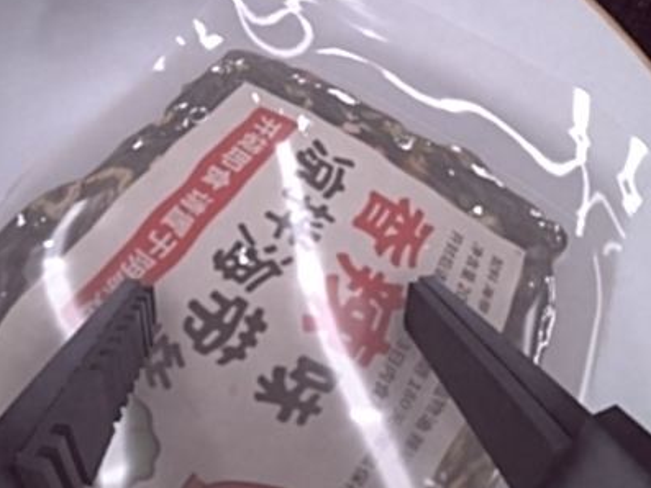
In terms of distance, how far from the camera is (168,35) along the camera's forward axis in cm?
13.9

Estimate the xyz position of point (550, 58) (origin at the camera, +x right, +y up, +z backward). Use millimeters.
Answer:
(123, 90, -171)

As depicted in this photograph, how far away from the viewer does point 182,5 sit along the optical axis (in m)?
0.148

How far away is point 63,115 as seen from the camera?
11.6cm

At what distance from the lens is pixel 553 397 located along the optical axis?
47mm

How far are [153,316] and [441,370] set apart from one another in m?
0.059

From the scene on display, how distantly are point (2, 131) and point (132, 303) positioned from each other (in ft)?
0.347

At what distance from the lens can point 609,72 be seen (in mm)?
180

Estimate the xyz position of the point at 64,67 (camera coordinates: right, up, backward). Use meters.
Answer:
(-0.105, 0.070, -0.125)

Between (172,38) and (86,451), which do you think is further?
(172,38)

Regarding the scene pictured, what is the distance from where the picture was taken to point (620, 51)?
196mm

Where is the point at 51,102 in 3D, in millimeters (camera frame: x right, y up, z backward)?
(-102, 51, -117)

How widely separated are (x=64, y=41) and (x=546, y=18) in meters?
0.266

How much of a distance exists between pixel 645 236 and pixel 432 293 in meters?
0.126

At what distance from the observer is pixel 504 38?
0.171 m

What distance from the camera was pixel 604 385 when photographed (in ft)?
0.346

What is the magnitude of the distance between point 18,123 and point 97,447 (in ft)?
0.424

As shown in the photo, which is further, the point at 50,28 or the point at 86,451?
the point at 50,28

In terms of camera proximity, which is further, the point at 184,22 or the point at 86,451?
the point at 184,22

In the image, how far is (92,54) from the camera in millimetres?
129

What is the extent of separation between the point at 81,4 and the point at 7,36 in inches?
1.67
